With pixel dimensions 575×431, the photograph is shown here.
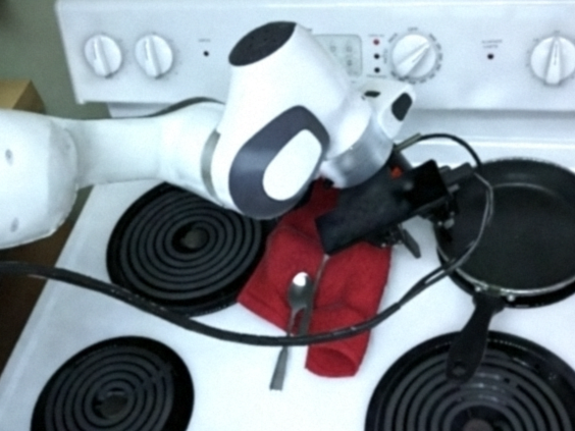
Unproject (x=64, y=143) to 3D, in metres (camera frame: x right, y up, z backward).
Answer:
(-0.172, 0.056, -0.603)

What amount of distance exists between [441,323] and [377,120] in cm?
26.7

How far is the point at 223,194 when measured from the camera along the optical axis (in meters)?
0.709

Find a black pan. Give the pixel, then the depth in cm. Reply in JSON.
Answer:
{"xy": [539, 195], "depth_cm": 97.4}

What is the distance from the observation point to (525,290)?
0.853 m

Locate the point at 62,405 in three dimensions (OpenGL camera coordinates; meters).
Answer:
(-0.260, -0.220, -0.903)

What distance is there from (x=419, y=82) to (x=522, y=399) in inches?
15.38

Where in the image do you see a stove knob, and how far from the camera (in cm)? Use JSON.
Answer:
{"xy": [96, 53], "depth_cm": 101.0}

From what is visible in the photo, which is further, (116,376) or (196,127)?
(116,376)

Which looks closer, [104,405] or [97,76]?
[104,405]

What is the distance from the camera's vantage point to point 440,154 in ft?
3.479

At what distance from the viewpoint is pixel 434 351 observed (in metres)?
0.872

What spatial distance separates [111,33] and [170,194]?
231 mm

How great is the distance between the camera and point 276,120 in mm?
694

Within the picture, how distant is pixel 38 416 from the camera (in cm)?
90.1

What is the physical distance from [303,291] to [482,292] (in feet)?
0.720

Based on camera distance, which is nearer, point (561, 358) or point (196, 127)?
point (196, 127)

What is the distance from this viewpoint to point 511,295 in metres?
0.864

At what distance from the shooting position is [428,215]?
33.97 inches
